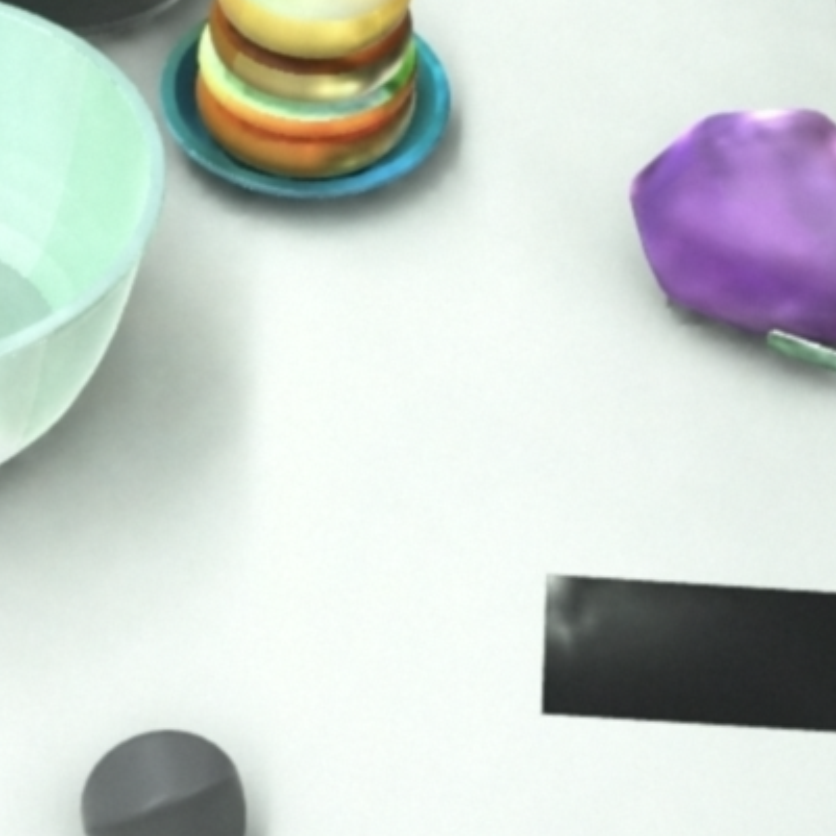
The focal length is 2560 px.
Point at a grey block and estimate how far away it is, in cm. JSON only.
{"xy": [167, 834], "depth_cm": 60.4}
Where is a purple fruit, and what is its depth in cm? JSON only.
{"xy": [776, 203], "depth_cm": 74.6}
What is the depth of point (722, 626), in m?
0.695
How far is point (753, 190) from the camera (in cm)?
74.9
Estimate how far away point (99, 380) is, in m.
0.747
